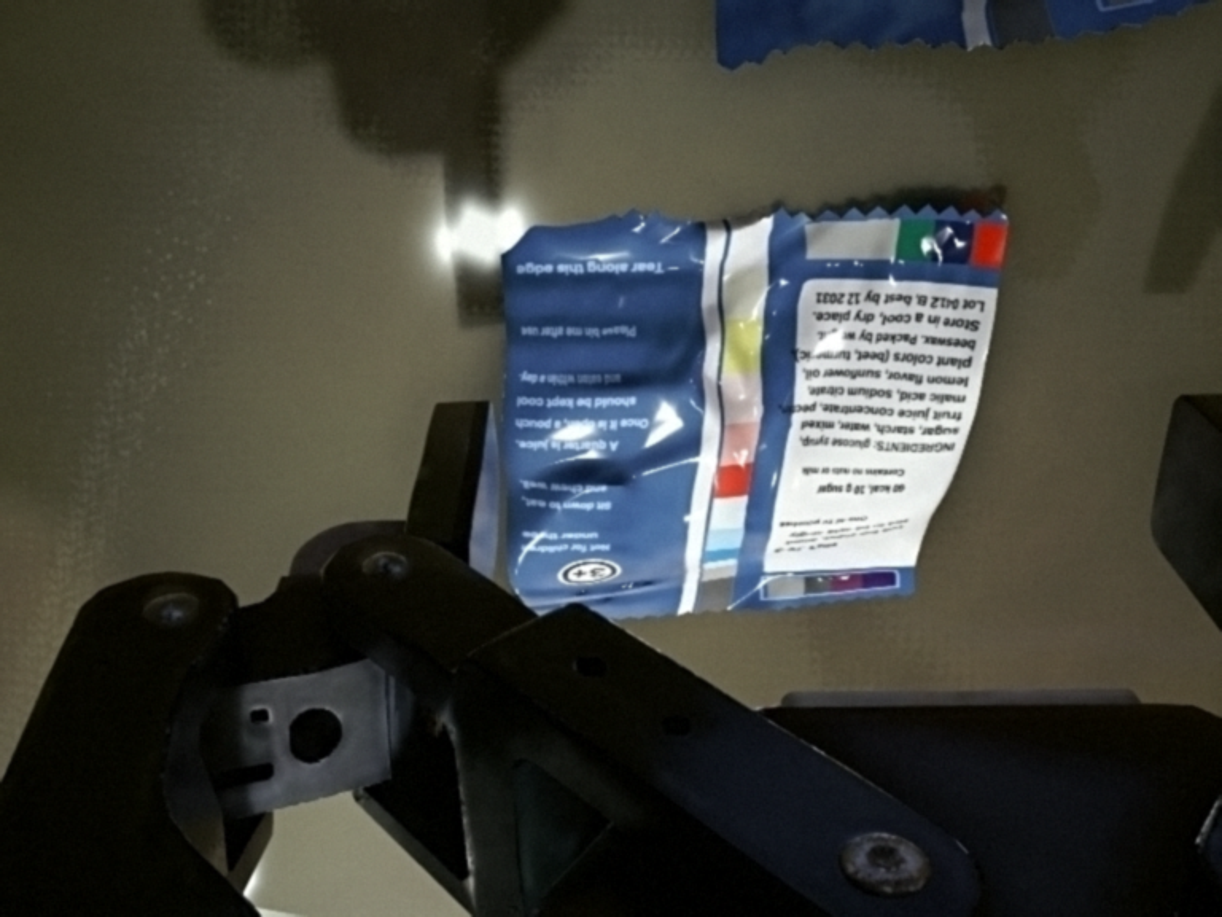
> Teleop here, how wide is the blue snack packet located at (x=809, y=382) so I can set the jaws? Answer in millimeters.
65 mm
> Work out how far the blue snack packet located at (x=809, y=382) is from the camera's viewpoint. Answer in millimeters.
170 mm
